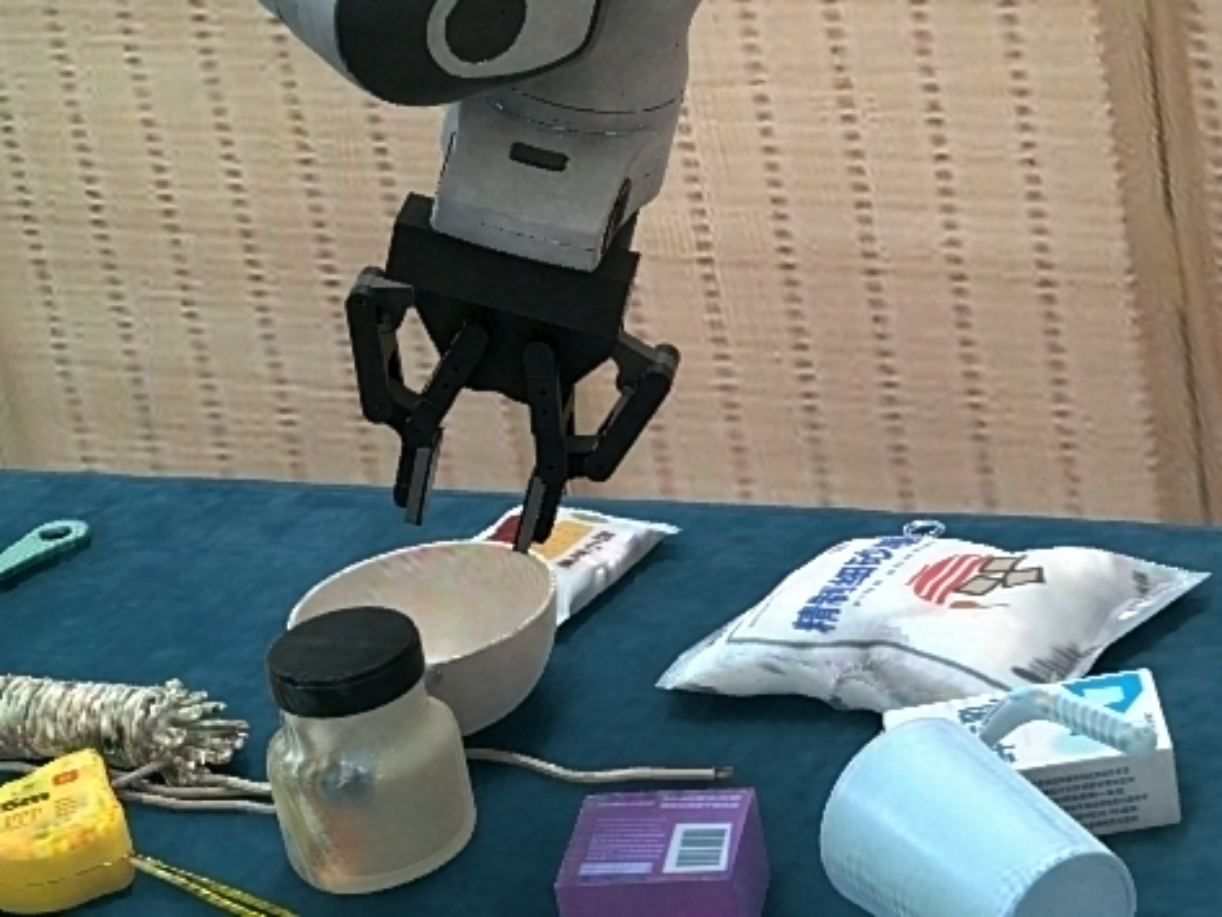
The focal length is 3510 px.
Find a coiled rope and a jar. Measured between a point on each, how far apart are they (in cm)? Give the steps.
Coiled rope: pixel (24, 724), depth ≈ 157.5 cm
Jar: pixel (402, 786), depth ≈ 143.3 cm
Offset in the image plane ≈ 18.7 cm
Depth offset = 157.5 − 143.3 = 14.2 cm
Distance = √(offset in the image plane² + depth offset²) = √(18.7² + 14.2²) = 23.5 cm
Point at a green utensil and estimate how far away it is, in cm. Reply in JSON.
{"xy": [40, 550], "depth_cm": 177.6}
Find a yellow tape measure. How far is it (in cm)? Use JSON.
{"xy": [68, 832], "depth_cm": 146.0}
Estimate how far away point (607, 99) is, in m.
1.305
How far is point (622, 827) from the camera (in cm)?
138.2
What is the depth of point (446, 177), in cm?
128.3
